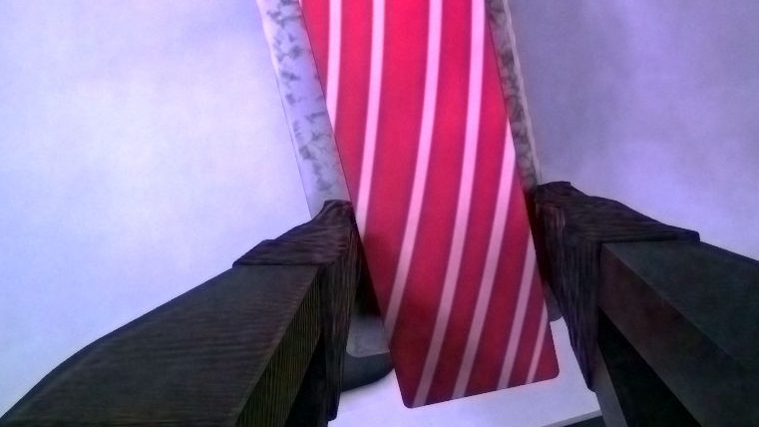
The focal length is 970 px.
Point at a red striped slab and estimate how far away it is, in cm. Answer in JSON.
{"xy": [436, 111], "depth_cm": 13.6}
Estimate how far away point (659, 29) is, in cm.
19.4
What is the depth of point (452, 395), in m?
0.145
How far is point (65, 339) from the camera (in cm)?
21.1
